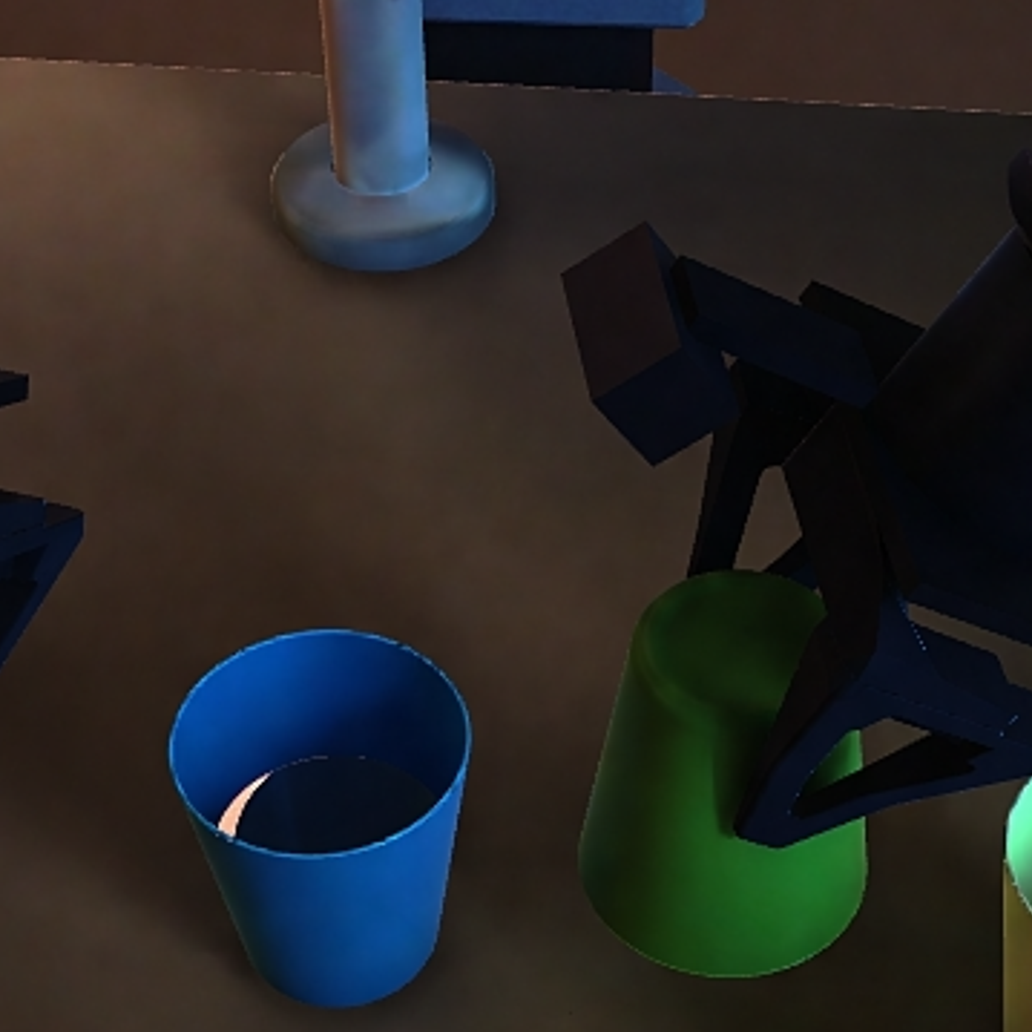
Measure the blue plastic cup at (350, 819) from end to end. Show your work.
Actual size ~ 10.0 cm
Endpoints: (273, 638), (416, 971)
Apparent size = sqrt((416 - 273)**2 + (971 - 638)**2) = 362 px
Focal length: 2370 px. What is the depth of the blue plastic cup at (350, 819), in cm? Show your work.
Depth = focal length * actual size / apparent size = 2370 * 10.0 / 362 = 65.5 cm
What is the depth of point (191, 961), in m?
0.672
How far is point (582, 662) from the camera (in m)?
0.752
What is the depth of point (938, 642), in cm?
53.0
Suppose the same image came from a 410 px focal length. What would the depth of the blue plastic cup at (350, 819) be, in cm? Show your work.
Depth = focal length * actual size / apparent size = 410 * 10.0 / 362 = 11.3 cm
